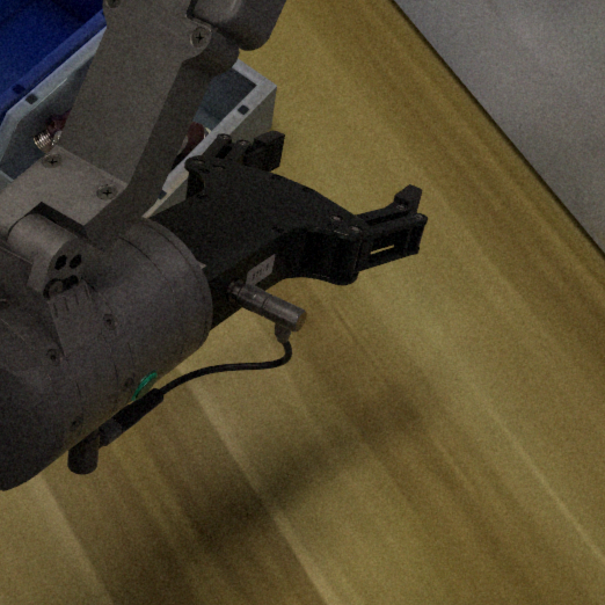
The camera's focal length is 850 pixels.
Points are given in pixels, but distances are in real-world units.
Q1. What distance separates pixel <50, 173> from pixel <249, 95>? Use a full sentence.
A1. Taking depth into account, pixel <50, 173> and pixel <249, 95> are 37.1 cm apart.

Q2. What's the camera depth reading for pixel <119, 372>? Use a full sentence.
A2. The distance between the lens and pixel <119, 372> is 25.8 cm.

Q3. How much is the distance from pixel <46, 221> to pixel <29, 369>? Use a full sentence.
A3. The vector from pixel <46, 221> to pixel <29, 369> has a length of 4.1 cm.

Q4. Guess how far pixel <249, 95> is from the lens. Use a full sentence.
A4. The camera is separated from pixel <249, 95> by 59.7 cm.

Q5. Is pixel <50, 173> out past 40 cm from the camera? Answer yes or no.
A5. no

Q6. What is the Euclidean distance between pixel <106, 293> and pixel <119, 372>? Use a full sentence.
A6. The vector from pixel <106, 293> to pixel <119, 372> has a length of 2.4 cm.

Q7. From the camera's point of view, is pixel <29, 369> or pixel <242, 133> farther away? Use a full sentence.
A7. Of pixel <242, 133> and pixel <29, 369>, the one with the larger depth is pixel <242, 133>.

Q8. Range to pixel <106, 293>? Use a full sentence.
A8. The depth of pixel <106, 293> is 25.9 cm.

